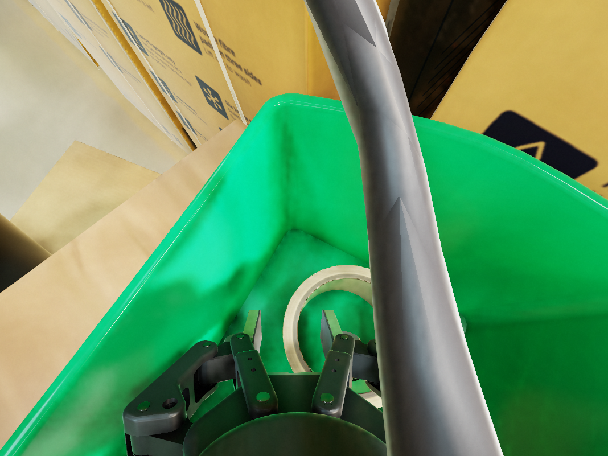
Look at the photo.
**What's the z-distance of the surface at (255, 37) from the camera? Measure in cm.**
24.9 cm

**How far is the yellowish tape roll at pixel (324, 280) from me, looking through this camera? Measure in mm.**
206 mm

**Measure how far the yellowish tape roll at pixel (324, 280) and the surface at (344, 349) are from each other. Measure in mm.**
63 mm

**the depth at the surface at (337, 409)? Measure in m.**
0.103 m

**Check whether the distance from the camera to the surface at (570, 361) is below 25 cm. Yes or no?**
yes

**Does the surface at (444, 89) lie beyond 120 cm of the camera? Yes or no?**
no

